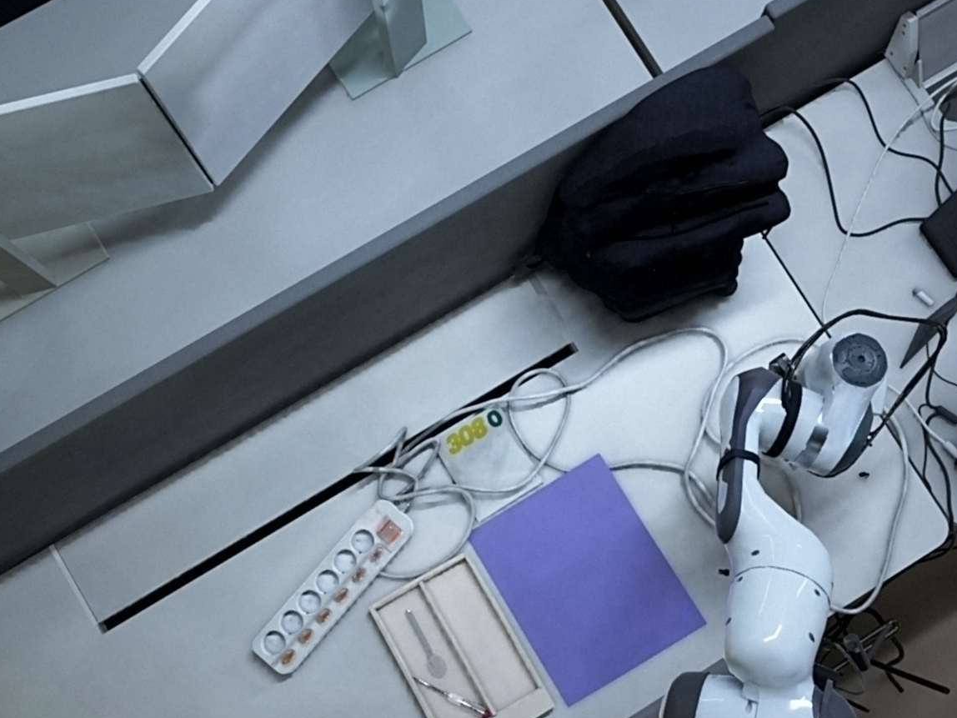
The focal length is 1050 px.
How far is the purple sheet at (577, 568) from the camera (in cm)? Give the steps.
Real size: about 32.4 cm
Edge pixels: (532, 493), (637, 666)
Size in the image = sqrt((637 - 532)^2 + (666 - 493)^2) = 202 px
Distance = focal length * real size / size in the image = 1050 * 32.4 / 202 = 168.4 cm
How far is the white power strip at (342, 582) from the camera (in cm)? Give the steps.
Real size: about 7.7 cm
Edge pixels: (320, 563), (358, 596)
Size in the image = sqrt((358 - 320)^2 + (596 - 563)^2) = 50 px
Distance = focal length * real size / size in the image = 1050 * 7.7 / 50 = 161.7 cm
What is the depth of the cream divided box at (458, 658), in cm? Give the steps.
Real size: about 18.0 cm
Edge pixels: (411, 686), (511, 629)
Size in the image = sqrt((511 - 411)^2 + (686 - 629)^2) = 115 px
Distance = focal length * real size / size in the image = 1050 * 18.0 / 115 = 164.3 cm
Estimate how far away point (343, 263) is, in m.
1.33
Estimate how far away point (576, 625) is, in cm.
168.2
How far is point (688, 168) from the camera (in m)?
1.34
